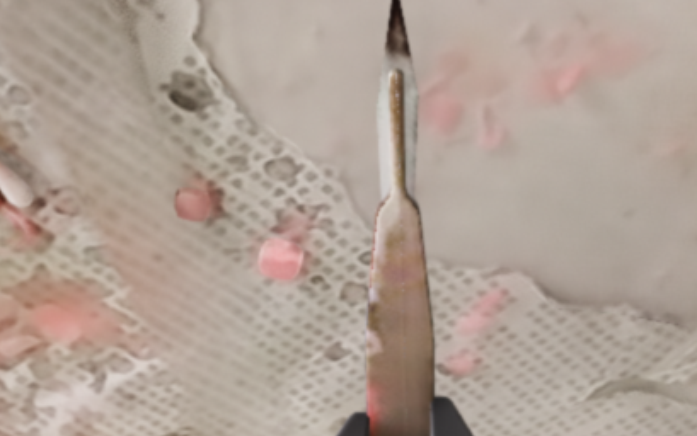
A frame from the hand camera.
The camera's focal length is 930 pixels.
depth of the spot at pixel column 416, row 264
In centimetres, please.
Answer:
roughly 13.3 centimetres
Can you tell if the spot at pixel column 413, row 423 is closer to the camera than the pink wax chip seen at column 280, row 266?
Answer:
yes
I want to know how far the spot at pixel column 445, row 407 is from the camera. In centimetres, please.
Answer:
roughly 14.6 centimetres
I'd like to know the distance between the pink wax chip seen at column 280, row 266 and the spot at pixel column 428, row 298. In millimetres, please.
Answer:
roughly 72 millimetres
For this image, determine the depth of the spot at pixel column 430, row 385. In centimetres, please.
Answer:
roughly 14.7 centimetres
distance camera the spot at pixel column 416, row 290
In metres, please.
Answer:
roughly 0.135 metres
